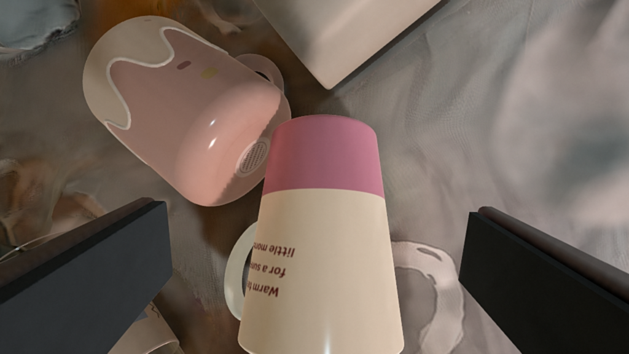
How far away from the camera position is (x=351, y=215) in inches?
4.91

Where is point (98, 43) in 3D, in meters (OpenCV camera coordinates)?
(-0.113, -0.070, 0.148)

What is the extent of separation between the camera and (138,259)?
0.061 m

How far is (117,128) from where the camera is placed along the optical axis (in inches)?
6.05

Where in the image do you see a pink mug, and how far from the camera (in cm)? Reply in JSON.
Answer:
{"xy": [210, 155], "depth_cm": 13.3}

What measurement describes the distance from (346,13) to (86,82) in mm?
141

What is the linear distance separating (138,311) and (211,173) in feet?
0.279

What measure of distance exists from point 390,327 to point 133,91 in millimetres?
161

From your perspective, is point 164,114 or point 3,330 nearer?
point 3,330

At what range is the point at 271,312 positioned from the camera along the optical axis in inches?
4.52

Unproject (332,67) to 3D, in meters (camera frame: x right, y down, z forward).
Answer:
(0.010, -0.058, 0.151)

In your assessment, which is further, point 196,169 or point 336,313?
point 196,169

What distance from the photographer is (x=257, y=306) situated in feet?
0.395

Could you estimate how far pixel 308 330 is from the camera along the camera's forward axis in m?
0.107

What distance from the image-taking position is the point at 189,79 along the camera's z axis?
0.136 metres

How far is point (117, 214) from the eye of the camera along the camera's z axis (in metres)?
0.060

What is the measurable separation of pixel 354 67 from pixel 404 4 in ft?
0.127
